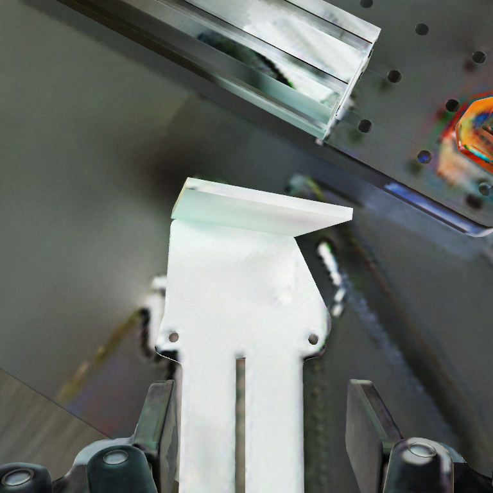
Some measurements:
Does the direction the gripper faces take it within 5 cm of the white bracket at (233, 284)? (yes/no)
yes
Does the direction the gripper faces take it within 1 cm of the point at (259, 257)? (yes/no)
no
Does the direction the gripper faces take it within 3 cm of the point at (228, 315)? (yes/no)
yes
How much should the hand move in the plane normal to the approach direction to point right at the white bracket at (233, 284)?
left by 0.9 cm; up by 2.1 cm
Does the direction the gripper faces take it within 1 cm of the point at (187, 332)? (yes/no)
no
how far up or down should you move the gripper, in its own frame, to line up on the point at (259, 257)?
up by 3.0 cm
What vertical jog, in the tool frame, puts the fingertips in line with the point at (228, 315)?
up by 1.1 cm
